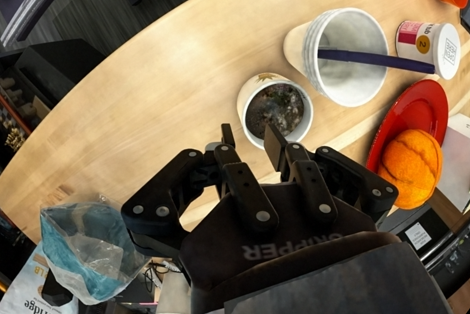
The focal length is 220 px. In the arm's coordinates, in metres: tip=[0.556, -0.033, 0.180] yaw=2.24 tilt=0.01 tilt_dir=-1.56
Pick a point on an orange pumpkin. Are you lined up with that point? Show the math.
Orange pumpkin: at (416, 167)
Where the gripper would land: (232, 97)
Error right in the image ≈ 0.278 m
Error up in the image ≈ -0.064 m
Image right, in the arm's axes = (cos(yaw), sin(yaw)) = (cos(2.24), sin(2.24)) = (-0.620, 0.784)
Image up, in the arm's axes = (-sin(yaw), cos(yaw)) = (-0.784, -0.620)
Move = error right · image right + error up · image up = 0.278 · (-0.620, 0.784) + (-0.064) · (-0.784, -0.620) = (-0.122, 0.258) m
Target = tip + move = (0.556, -0.033) + (-0.122, 0.258) = (0.434, 0.225) m
Length of the move = √((-0.122)² + 0.258²) = 0.285 m
Lined up (within 0.02 m)? 0.285 ≥ 0.02, so no
